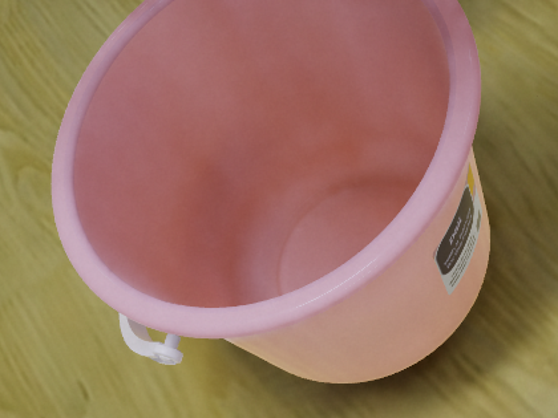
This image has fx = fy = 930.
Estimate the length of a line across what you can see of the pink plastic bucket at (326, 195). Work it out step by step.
Actual size ≈ 20.4 cm
Edges: (52, 191), (482, 191)
Apparent size = 482 - 52 = 430 px
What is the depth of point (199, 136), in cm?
53.4
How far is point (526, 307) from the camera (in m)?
0.515
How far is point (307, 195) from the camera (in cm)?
59.6
